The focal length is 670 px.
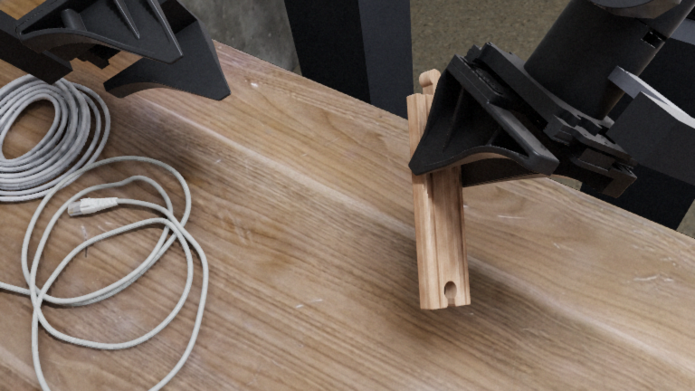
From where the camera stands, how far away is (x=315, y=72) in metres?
1.135

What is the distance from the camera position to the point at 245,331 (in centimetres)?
57.6

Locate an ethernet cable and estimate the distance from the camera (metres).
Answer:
(60, 94), 0.752 metres

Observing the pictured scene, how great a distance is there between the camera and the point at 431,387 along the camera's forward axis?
1.744 feet

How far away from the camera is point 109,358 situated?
1.890 feet

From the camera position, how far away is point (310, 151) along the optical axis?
675mm

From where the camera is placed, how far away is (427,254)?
45.5cm

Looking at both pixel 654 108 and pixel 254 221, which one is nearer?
pixel 654 108

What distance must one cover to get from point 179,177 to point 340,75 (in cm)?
49.4

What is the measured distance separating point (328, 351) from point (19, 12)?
24.19 inches

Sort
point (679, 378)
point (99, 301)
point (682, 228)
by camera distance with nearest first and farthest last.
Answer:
point (679, 378)
point (99, 301)
point (682, 228)

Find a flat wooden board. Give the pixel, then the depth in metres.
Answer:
(441, 219), 0.465 metres

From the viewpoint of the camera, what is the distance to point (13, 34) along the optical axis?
20.82 inches

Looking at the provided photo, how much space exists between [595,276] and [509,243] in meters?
0.076

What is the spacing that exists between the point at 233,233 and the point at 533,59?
0.344 m

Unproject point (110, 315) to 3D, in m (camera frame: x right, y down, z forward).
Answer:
(-0.212, 0.107, 0.599)

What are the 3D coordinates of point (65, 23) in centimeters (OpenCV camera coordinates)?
(-20.2, -12.3, 47.9)

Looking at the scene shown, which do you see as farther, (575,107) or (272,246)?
(272,246)

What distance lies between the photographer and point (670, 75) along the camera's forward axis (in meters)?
0.744
